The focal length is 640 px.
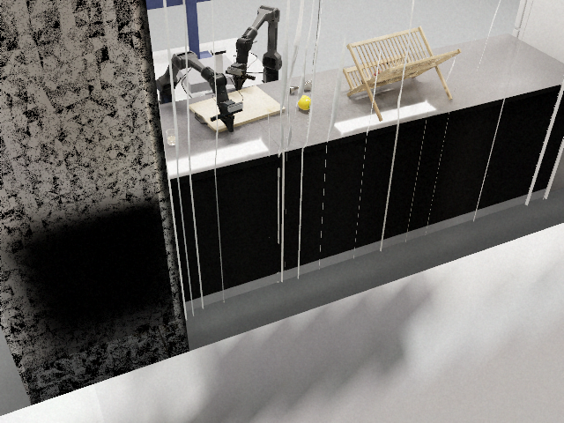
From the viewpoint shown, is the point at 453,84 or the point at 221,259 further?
the point at 453,84

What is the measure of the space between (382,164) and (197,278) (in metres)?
1.041

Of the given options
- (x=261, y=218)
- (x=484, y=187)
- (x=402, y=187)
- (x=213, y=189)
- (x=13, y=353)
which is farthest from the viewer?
(x=484, y=187)

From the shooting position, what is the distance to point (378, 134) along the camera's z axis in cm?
295.3

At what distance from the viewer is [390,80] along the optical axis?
320.2cm

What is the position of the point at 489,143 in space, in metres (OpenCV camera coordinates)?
(1.088, -0.358, 3.341)

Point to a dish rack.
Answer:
(392, 77)

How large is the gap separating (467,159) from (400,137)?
51.9 centimetres

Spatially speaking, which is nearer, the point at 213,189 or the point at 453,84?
the point at 213,189

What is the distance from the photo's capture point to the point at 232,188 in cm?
277.0

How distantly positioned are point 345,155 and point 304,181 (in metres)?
0.225

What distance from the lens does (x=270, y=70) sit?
339.8 centimetres

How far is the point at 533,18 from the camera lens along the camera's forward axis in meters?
3.612

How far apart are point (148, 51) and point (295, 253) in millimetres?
1428

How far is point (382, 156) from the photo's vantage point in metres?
3.054

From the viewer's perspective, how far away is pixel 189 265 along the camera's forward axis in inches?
115.09

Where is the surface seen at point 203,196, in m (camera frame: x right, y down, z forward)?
(-0.338, -0.062, 2.729)

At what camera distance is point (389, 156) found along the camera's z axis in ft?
10.097
